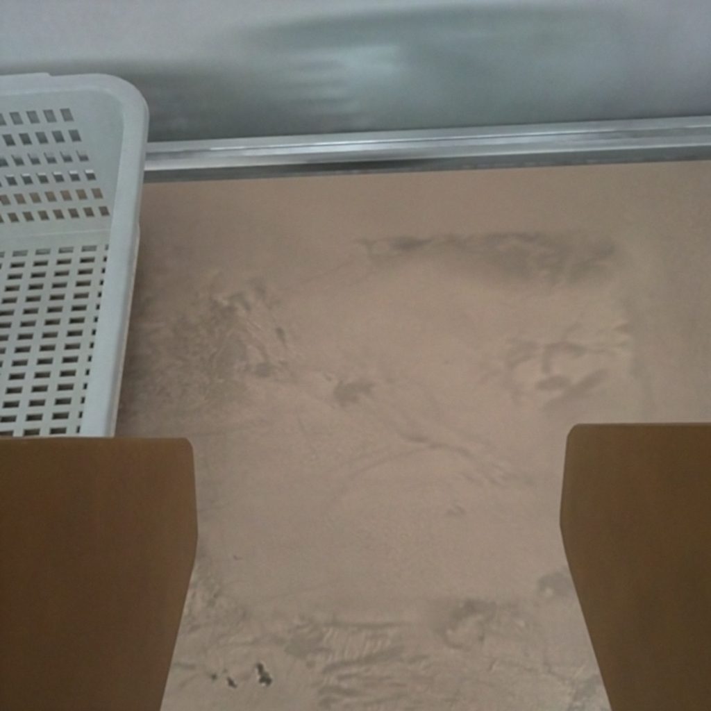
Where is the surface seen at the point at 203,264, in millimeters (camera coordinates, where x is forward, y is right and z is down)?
(500, -102, -61)

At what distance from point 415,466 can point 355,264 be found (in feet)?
0.477

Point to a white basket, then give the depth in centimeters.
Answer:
(105,105), 44.1 centimeters

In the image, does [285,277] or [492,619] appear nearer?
[492,619]

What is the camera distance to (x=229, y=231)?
51.2 cm

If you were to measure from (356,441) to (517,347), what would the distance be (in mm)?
114

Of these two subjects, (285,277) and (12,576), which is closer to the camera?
(12,576)

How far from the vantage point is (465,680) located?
1.199 feet

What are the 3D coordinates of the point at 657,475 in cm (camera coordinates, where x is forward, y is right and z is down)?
(6.3, 2.5, 1.0)

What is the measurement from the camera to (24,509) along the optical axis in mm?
44

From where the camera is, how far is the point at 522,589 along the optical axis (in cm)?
38.4

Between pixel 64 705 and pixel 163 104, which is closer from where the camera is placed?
pixel 64 705

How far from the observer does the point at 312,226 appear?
0.509 meters

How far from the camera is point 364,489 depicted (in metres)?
0.416

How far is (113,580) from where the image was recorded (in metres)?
0.060

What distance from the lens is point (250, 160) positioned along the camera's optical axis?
570mm

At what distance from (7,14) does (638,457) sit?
0.607 m

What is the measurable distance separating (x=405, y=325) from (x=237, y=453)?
0.424ft
